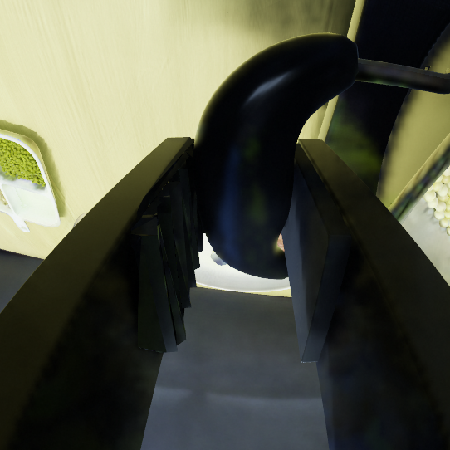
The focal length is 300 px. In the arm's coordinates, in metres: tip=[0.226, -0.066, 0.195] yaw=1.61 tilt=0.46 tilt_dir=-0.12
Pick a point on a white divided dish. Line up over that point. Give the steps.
White divided dish: pixel (36, 198)
Spot straight below the gripper: (264, 29)
Error right in the picture ≈ -0.279 m
Error up in the picture ≈ -0.189 m
Picture right, in the arm's axes = (cos(yaw), sin(yaw)) = (cos(1.61), sin(1.61)) = (-0.039, 0.999)
Picture up, in the arm's axes = (-sin(yaw), cos(yaw)) = (-0.999, -0.039)
Move = error right × picture right + error up × picture up = -0.279 × (-0.039, 0.999) + (-0.189) × (-0.999, -0.039) = (0.200, -0.271) m
New position = tip + move = (0.226, -0.066) + (0.200, -0.271) = (0.426, -0.337) m
Distance to move = √(0.200² + (-0.271)²) = 0.337 m
Lined up already (within 0.02 m)? 0.337 ≥ 0.02, so no
